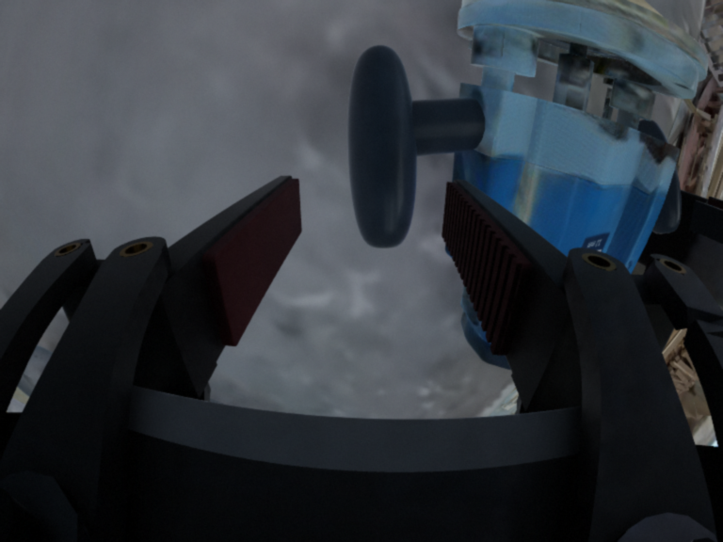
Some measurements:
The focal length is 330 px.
Input: How far is the spot at (x=615, y=171) from where the picture was taken, in inches? No need to be exact. Don't use digits.
Output: five inches
Input: Which of the two, the spot at (x=236, y=231) or the spot at (x=643, y=203), is further from the camera?
Output: the spot at (x=643, y=203)
Input: What is the depth value of the spot at (x=545, y=112), in inches? No need to be exact. Don't use digits.
Output: five inches
Input: how far between the spot at (x=489, y=163) and the spot at (x=643, y=203)
Use inches. No need to be exact. Don't use digits.
Output: four inches
Input: More than 4 inches between the camera and the spot at (x=629, y=80)? True or false?
Output: true
Input: Where along the depth axis is the spot at (x=489, y=163), counting from the camera, in inches? No need to be exact. Don't use digits.
Output: six inches
Input: Along the viewing direction, how far away is the spot at (x=612, y=219), in inches? No need to be exact. Don't use digits.
Output: seven inches
